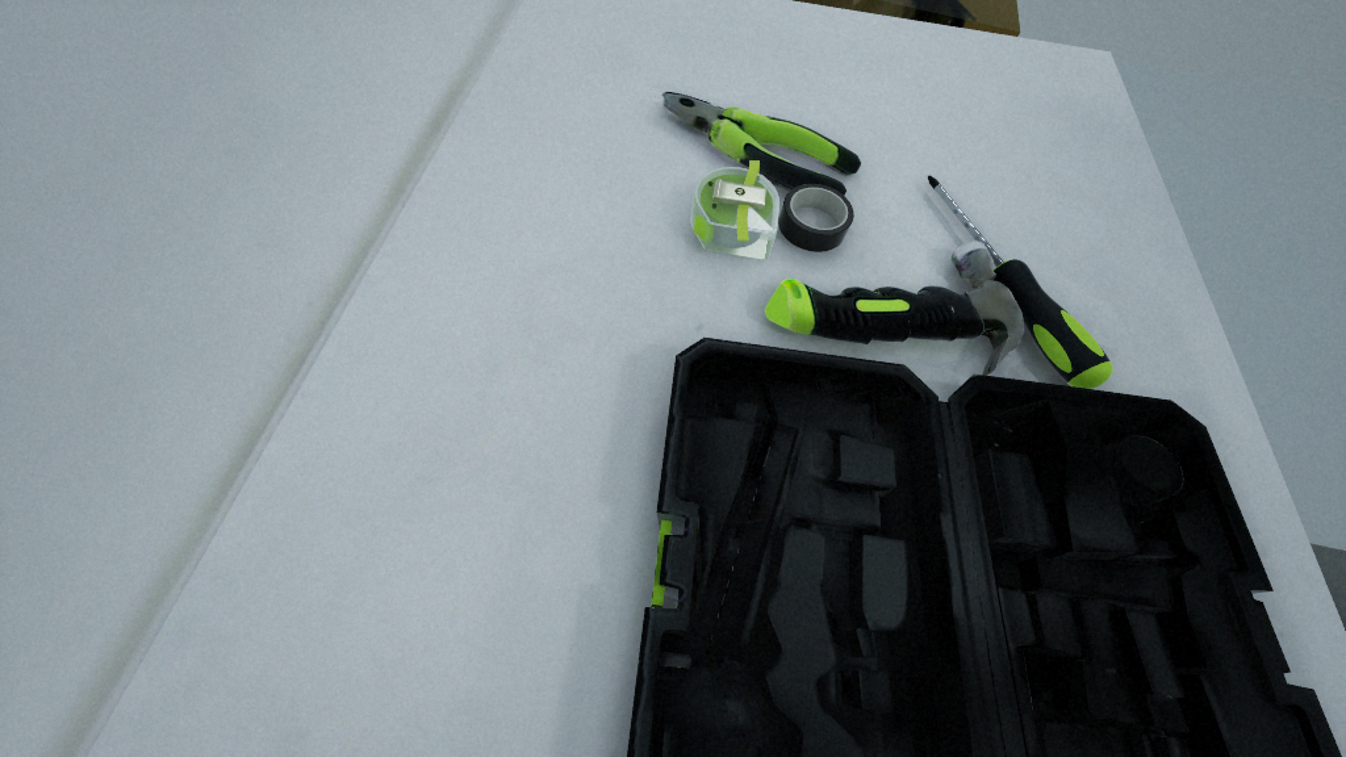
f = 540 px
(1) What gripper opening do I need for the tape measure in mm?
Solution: 60
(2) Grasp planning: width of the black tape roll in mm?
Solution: 50
